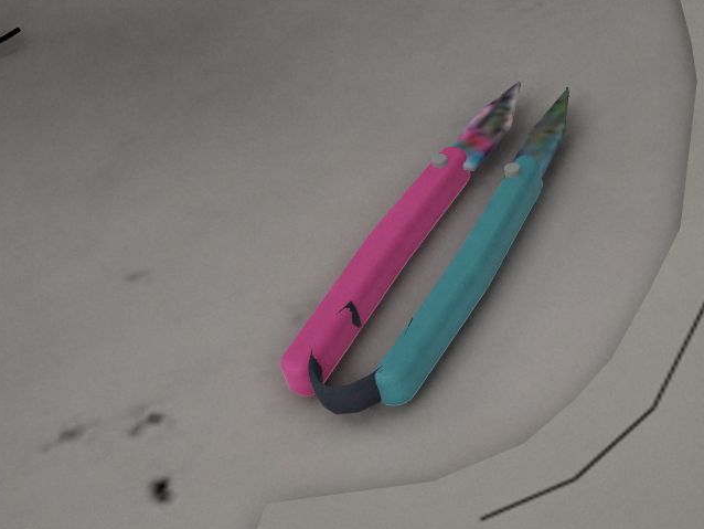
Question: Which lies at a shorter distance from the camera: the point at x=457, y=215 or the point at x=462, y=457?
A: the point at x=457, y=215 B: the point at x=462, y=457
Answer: B

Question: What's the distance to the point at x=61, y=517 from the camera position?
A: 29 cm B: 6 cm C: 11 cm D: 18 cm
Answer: D

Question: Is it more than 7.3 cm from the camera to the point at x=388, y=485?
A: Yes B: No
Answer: A

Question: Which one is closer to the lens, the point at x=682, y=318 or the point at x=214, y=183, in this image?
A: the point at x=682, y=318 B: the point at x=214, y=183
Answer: A

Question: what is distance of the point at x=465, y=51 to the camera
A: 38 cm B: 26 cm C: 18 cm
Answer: B

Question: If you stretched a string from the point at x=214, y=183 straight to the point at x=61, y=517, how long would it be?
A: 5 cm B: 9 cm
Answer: B

